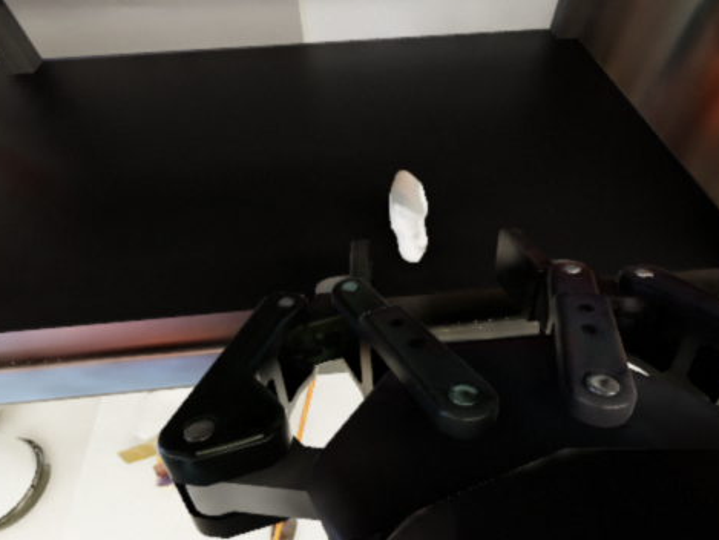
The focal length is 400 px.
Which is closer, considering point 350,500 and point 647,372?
point 350,500

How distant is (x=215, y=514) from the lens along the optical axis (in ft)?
0.247

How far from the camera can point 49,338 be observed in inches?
8.61

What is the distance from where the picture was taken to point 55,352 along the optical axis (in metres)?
0.211

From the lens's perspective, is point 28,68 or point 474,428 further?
point 28,68

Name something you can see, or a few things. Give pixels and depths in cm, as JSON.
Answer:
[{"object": "paper towel holder", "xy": [31, 499], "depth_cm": 73.9}]

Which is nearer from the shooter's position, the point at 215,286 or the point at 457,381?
the point at 457,381

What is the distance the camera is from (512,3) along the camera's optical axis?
41.0 centimetres

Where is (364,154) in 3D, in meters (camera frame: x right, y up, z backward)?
(0.005, 0.082, -0.308)

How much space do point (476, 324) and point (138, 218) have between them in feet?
0.737

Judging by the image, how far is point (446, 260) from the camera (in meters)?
0.241

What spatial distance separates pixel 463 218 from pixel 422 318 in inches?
3.27

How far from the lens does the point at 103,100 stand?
1.209 feet

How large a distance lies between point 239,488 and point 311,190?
23.2 cm

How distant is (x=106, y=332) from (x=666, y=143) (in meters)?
0.398

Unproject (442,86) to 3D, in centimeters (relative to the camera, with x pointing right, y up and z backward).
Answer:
(7.4, 15.4, -36.3)

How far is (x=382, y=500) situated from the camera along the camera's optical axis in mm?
60

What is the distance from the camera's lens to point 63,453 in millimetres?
813
